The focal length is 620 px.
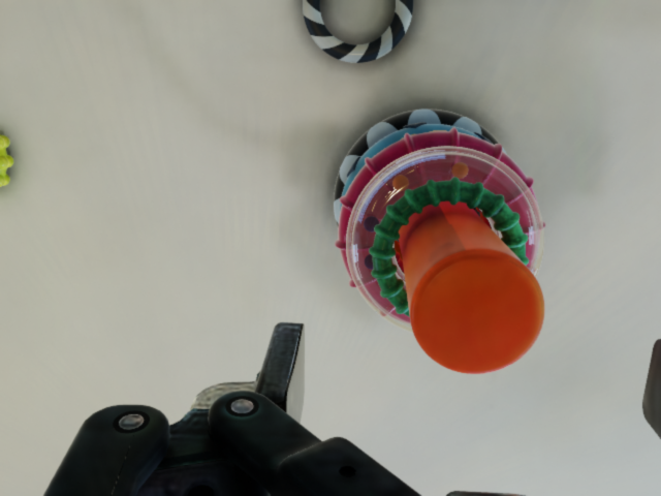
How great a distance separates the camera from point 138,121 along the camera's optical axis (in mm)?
373

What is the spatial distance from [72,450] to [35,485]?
16.39 inches

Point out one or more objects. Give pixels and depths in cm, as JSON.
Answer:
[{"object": "green ring", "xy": [470, 196], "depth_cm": 24.1}, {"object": "orange rod", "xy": [457, 277], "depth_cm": 18.6}]

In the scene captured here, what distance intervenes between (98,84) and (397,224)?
0.222 metres

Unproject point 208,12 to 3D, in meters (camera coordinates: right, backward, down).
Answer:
(-0.069, -0.353, -0.133)

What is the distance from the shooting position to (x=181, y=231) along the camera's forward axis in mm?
390

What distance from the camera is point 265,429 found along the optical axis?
0.347 feet

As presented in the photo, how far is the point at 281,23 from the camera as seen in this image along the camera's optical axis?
1.155ft

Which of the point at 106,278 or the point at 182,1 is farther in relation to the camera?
the point at 106,278

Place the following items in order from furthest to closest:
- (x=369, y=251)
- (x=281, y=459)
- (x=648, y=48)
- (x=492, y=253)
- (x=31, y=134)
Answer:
(x=31, y=134) > (x=648, y=48) > (x=369, y=251) > (x=492, y=253) > (x=281, y=459)

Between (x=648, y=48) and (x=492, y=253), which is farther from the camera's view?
(x=648, y=48)

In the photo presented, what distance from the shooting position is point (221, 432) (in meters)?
0.107

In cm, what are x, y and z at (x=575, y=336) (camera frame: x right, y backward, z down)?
(15.4, -39.2, 5.5)

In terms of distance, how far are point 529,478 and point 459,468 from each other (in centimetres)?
4.8

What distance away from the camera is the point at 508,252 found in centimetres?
19.0

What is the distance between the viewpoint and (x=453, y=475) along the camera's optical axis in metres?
0.426

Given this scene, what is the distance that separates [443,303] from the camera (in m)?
0.188

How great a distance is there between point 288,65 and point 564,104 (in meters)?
0.158
